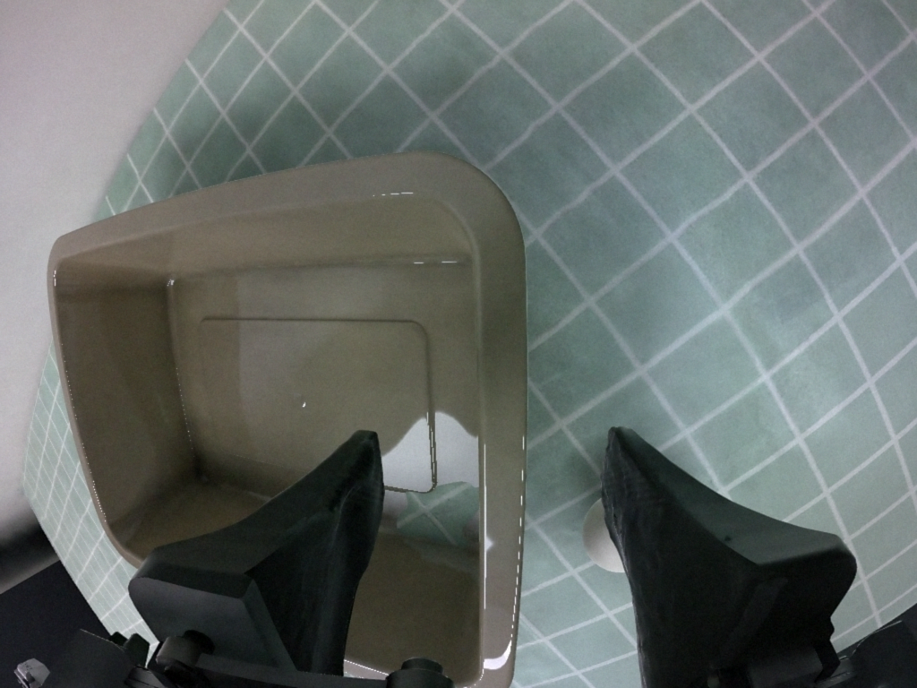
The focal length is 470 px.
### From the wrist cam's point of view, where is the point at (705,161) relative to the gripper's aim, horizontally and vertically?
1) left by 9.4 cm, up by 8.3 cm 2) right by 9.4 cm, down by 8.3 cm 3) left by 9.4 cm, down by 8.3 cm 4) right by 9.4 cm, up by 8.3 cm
4

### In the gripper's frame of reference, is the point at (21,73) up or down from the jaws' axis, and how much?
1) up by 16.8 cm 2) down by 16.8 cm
1

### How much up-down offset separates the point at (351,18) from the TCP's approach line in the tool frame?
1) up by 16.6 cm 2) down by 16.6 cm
1

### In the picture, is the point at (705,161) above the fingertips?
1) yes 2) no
1

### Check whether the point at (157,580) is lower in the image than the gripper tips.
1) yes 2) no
1

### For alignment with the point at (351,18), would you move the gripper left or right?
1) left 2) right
1

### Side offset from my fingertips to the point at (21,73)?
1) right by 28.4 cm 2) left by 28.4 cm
2

